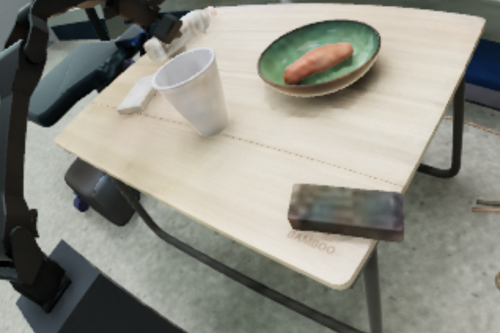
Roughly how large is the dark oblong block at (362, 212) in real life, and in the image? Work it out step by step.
True span ≈ 12.3 cm
Edge pixels: (289, 205), (402, 217)
Span in the image = √((402 − 289)² + (217 − 205)²) = 114 px
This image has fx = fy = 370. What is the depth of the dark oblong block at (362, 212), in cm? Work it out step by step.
Distance = focal length × true span ÷ span in the image = 370 × 12.3 ÷ 114 = 39.9 cm
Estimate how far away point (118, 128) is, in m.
0.698
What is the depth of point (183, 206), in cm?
49.9
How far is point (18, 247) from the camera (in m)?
0.391
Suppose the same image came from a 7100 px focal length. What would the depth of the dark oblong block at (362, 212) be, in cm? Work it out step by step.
Distance = focal length × true span ÷ span in the image = 7100 × 12.3 ÷ 114 = 766.1 cm
